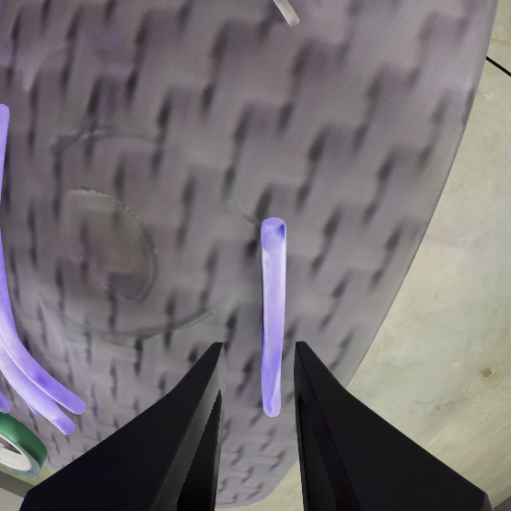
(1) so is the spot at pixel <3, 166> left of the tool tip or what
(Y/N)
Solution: Y
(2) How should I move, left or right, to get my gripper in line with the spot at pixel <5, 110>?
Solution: left
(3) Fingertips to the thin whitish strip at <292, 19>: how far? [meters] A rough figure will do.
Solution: 0.10m
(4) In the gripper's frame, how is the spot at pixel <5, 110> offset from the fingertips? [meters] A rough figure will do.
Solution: left: 0.07m / up: 0.08m / forward: 0.01m
